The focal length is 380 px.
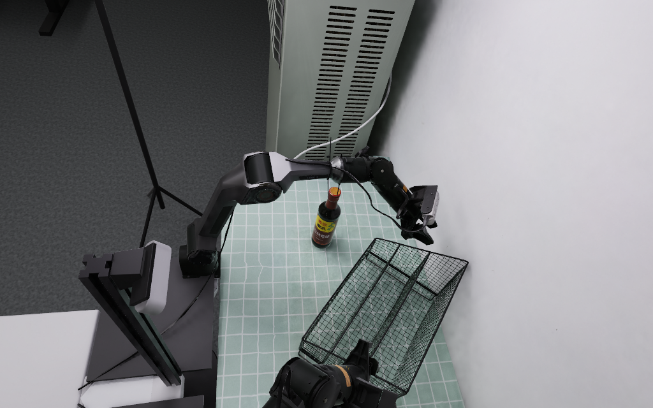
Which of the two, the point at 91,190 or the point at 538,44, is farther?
the point at 91,190

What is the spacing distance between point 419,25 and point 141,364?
3.936 feet

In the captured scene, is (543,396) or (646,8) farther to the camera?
(543,396)

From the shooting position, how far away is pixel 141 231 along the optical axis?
191.2 cm

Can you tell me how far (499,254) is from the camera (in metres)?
0.815

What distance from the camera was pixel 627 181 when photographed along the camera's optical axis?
53.9cm

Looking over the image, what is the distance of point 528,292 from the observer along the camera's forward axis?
2.406ft

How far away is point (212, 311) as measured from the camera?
95.6 centimetres

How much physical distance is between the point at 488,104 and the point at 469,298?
46.3 cm

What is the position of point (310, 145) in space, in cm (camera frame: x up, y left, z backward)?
(21.3, 5.9, -136.2)

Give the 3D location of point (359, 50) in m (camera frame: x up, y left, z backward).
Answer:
(0.441, -0.096, -1.082)

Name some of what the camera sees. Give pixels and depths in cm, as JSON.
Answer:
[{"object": "dark seasoning bottle", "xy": [319, 236], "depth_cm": 109.4}, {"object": "black wire rack", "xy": [404, 392], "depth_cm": 71.5}]

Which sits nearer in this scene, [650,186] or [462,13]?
[650,186]

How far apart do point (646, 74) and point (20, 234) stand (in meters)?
2.310

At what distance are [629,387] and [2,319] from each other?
4.055 ft

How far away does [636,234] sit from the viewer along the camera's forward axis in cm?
52.9

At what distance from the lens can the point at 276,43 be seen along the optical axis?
45.74 inches

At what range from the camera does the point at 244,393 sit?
88.2 centimetres
